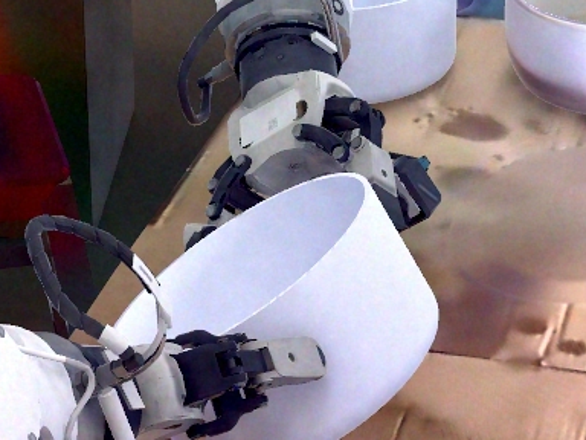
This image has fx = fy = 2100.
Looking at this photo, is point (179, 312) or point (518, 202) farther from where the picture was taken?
point (518, 202)
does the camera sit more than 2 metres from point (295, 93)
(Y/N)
N
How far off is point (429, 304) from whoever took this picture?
1.09 metres
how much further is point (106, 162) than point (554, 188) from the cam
1.46 metres
